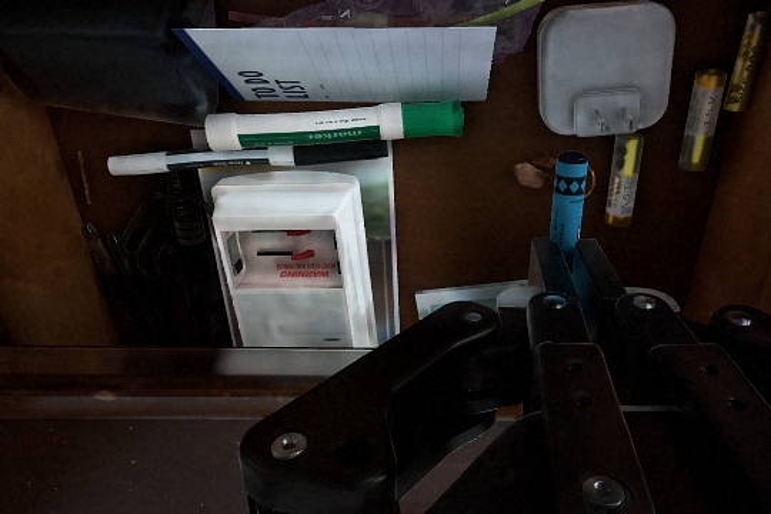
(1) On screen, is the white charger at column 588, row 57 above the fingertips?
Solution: Yes.
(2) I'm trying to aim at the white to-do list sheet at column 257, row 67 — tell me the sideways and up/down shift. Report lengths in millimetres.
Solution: 117 millimetres left and 43 millimetres up.
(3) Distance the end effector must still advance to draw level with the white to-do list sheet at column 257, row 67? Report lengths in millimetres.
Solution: 115 millimetres.
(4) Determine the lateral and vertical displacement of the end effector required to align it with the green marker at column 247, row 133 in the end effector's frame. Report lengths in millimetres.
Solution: 128 millimetres left and 13 millimetres up.
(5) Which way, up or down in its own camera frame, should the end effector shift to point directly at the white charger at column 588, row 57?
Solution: Up.
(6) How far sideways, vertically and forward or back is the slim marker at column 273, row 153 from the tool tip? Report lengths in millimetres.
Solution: 120 millimetres left, 1 millimetre up and 129 millimetres forward.
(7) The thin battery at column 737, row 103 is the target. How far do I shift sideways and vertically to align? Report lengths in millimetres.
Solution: 108 millimetres right and 24 millimetres up.
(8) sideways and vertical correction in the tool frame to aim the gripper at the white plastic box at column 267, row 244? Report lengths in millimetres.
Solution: Aligning the claw with the white plastic box at column 267, row 244 in gripper coordinates takes 126 millimetres left and 44 millimetres down.
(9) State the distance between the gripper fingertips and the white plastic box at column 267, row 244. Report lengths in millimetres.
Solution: 179 millimetres.
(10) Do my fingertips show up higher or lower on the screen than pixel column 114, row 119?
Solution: The fingertips are lower in the image.
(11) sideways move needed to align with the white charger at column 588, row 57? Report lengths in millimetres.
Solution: 31 millimetres right.
